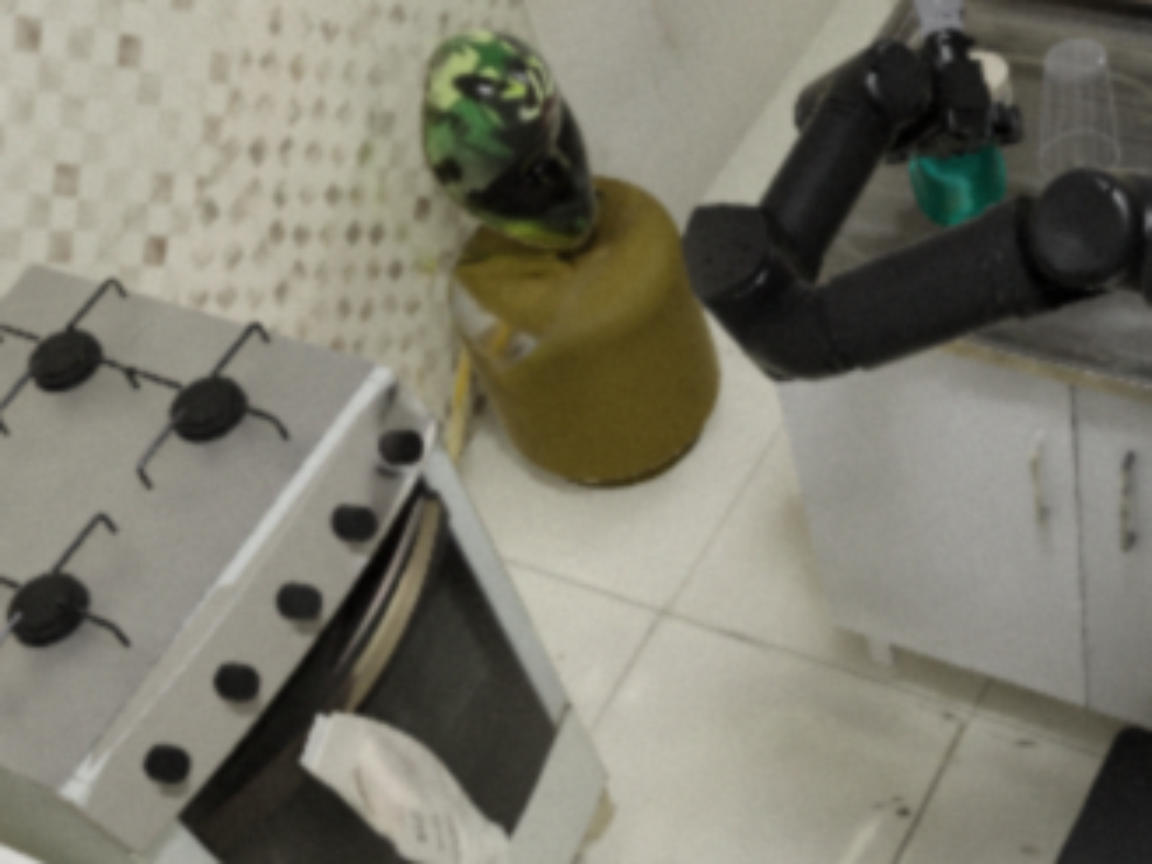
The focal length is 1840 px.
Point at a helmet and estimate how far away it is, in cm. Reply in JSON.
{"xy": [509, 155], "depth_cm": 258.2}
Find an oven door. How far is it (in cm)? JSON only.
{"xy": [260, 851], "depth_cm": 190.8}
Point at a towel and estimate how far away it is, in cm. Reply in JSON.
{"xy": [418, 785], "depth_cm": 195.2}
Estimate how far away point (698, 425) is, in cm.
296.1
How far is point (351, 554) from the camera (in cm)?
188.4
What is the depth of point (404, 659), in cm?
202.8
